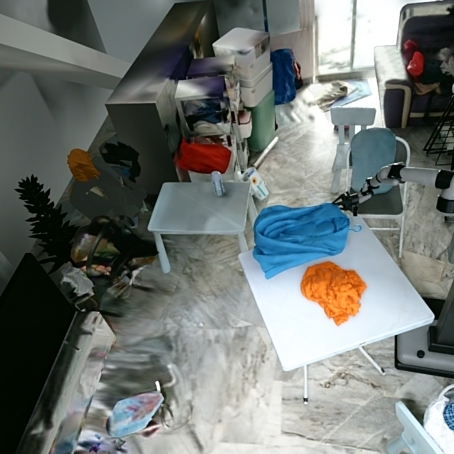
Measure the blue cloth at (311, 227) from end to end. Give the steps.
Physical span ≈ 52.0 cm
Edges: (254, 248), (346, 215)
Span in pixels = √((346 - 254)² + (248 - 215)²) = 98 px
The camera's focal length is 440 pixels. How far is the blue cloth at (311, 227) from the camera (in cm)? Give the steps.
Depth = focal length · physical span / span in pixels = 440 · 52.0 / 98 = 233.5 cm
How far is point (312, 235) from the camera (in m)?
2.321
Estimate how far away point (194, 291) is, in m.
3.275
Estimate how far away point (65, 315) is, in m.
2.684
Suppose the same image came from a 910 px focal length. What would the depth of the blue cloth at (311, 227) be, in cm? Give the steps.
Depth = focal length · physical span / span in pixels = 910 · 52.0 / 98 = 482.9 cm
